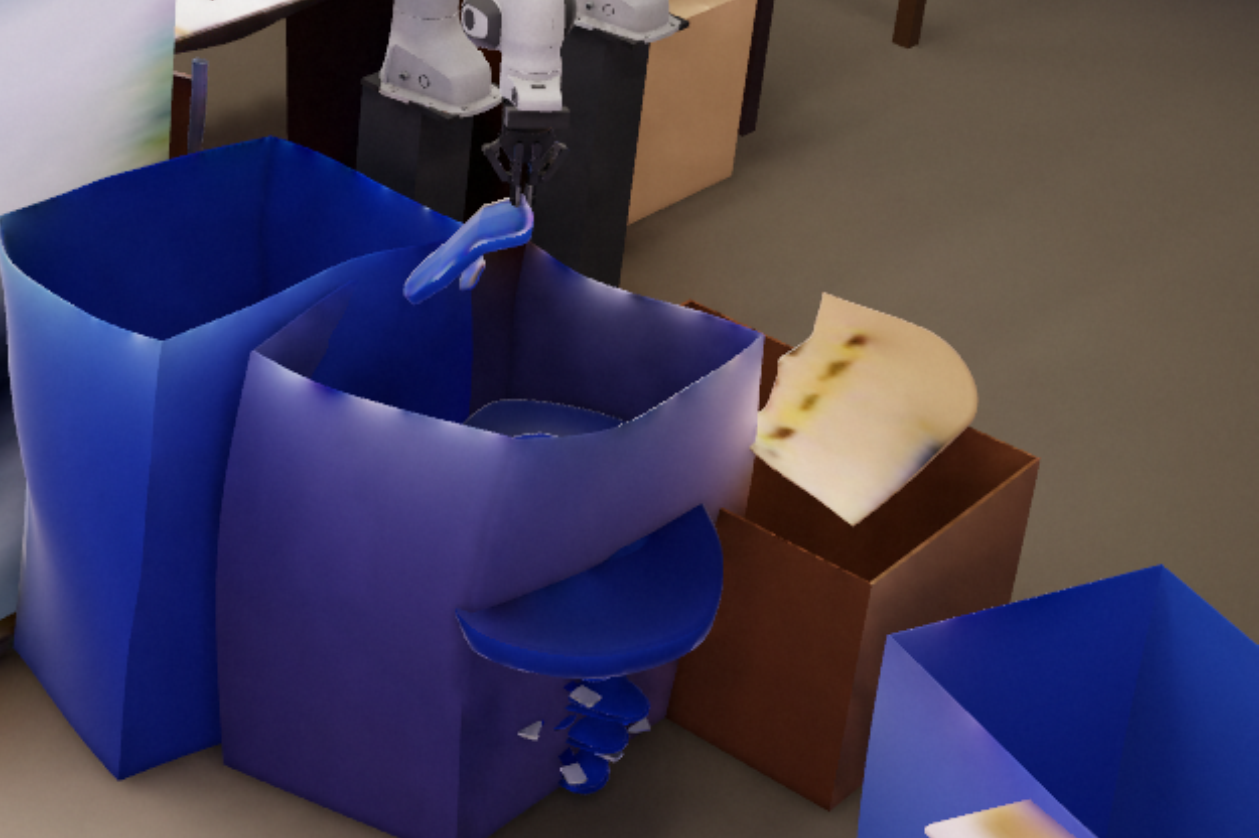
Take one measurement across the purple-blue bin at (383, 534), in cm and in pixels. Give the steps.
Real size ≈ 91.2 cm
Opposite edges: (346, 815), (564, 266)
Apparent size = √((564 − 346)² + (815 − 266)²) = 591 px
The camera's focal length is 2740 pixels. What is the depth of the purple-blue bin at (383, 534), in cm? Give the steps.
Depth = focal length × real size / apparent size = 2740 × 91.2 / 591 = 422.8 cm
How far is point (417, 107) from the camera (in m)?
4.66
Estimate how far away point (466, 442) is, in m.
3.81
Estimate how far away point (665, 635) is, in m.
3.94
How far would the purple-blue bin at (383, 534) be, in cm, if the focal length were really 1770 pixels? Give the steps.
Depth = focal length × real size / apparent size = 1770 × 91.2 / 591 = 273.1 cm
